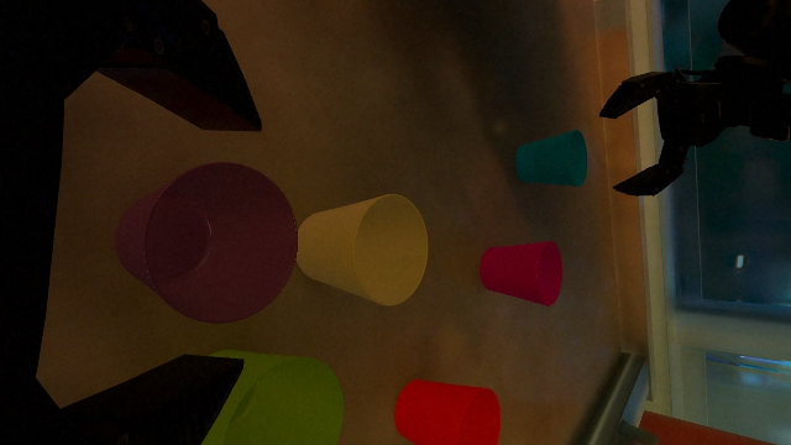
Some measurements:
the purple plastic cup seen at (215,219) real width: 3.6 inches
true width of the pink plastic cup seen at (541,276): 2.6 inches
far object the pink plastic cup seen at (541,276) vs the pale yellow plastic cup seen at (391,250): The pink plastic cup
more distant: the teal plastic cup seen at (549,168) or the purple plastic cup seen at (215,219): The teal plastic cup
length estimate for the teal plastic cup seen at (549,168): 4.2 inches
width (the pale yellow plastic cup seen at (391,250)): 4.0 inches
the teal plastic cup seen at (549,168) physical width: 2.6 inches
